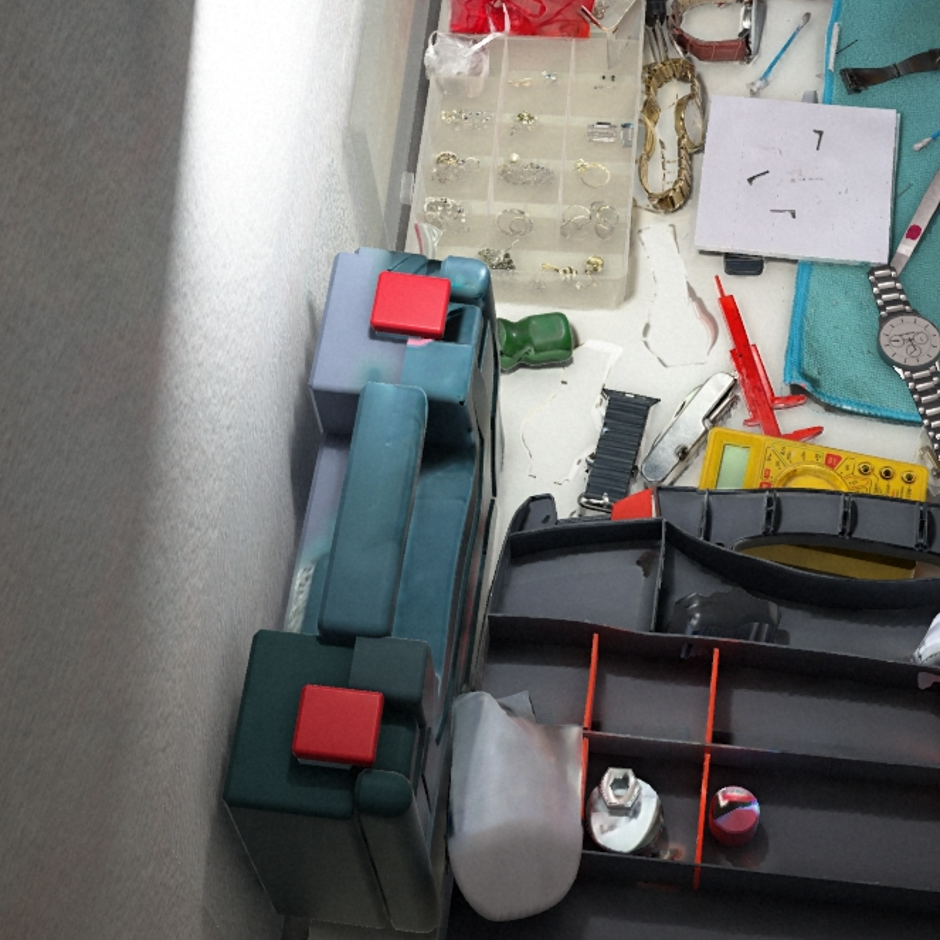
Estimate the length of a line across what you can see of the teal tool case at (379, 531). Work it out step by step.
True span ≈ 33.6 cm
Endpoints: (320, 920), (422, 253)
Apparent span = √((422 - 320)² + (920 - 253)²) = 675 px
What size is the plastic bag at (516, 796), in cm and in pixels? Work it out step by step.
True span ≈ 11.4 cm
Endpoints: (509, 920), (523, 692)
Apparent span = √((523 - 509)² + (920 - 692)²) = 228 px
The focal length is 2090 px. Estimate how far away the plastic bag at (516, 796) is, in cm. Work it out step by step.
Depth = focal length × true span / apparent span = 2090 × 11.4 / 228 = 104.5 cm
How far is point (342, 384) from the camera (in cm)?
104.6
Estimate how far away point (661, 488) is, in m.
1.150
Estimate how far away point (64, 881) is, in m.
0.734
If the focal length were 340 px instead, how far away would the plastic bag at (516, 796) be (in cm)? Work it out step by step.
Depth = focal length × true span / apparent span = 340 × 11.4 / 228 = 17.0 cm
